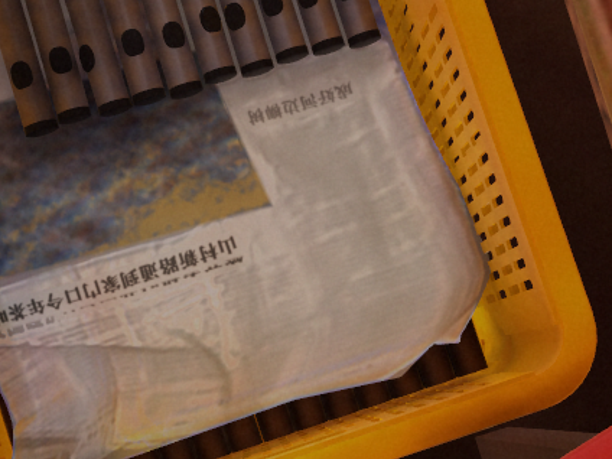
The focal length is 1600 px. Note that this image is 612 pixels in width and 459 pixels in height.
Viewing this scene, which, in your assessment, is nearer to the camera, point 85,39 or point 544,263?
point 544,263

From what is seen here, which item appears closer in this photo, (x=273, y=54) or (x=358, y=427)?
(x=358, y=427)

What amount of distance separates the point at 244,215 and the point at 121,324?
11.1 centimetres

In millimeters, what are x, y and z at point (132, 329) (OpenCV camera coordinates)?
(-118, 68, 1082)

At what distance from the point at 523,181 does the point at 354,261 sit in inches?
7.40

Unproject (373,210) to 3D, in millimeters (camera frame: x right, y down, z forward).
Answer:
(46, -13, 1096)

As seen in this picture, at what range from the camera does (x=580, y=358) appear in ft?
3.041

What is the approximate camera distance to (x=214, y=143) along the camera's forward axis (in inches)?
43.22

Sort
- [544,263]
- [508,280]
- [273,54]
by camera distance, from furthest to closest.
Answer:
1. [273,54]
2. [508,280]
3. [544,263]

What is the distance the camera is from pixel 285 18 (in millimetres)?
1088

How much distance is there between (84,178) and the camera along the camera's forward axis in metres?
1.092

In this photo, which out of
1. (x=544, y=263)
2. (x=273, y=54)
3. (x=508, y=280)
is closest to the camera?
(x=544, y=263)

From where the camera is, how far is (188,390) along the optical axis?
1.066 meters

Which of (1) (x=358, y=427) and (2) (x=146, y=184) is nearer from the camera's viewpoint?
(1) (x=358, y=427)

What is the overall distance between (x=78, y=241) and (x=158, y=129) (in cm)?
9.4

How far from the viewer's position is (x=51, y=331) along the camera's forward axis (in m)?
1.080

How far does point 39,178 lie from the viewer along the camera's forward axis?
1.091 m

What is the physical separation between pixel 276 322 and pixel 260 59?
0.179 m

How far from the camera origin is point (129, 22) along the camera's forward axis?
108.4 centimetres

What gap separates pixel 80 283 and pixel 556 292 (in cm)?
33.6

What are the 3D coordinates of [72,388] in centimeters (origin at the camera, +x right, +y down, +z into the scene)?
(-15.7, 10.7, 107.5)

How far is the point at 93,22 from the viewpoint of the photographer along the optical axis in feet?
3.554

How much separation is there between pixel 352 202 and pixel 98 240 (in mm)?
175
